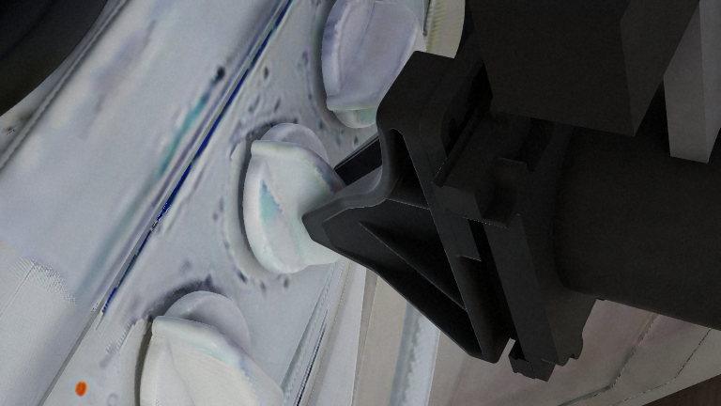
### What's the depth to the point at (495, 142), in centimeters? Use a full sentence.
In this image, the depth of the point at (495, 142) is roughly 21.9 cm.

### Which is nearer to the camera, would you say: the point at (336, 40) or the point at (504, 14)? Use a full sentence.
Of the two, the point at (336, 40) and the point at (504, 14), the one nearest the camera is the point at (504, 14).

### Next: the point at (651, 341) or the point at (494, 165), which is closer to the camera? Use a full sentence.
Measured from the camera, the closer of the point at (651, 341) and the point at (494, 165) is the point at (494, 165).

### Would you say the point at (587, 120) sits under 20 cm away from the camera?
Yes.

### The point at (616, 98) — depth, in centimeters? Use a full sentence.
Seen from the camera, the point at (616, 98) lies at a depth of 16.6 cm.

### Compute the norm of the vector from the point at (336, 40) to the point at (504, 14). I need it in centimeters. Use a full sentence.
The actual distance between the point at (336, 40) and the point at (504, 14) is close to 20.7 cm.

